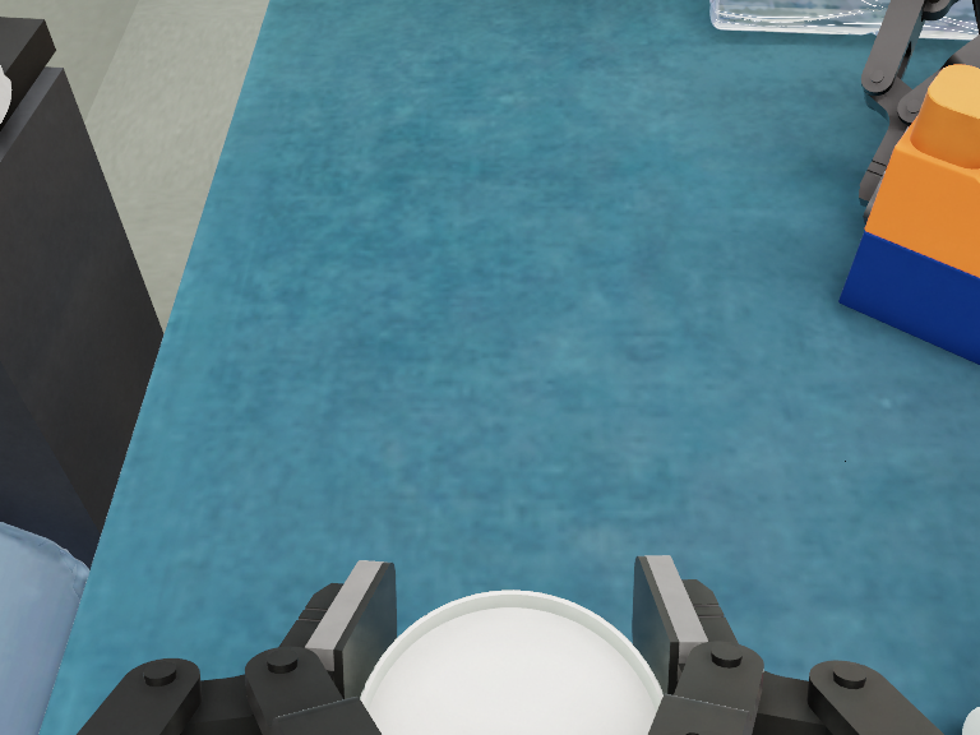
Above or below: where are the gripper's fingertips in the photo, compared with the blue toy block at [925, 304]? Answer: below
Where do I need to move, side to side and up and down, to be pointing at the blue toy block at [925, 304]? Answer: 6.2 inches right, then 1.0 inches up
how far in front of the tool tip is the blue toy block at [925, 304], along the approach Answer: approx. 7.1 inches
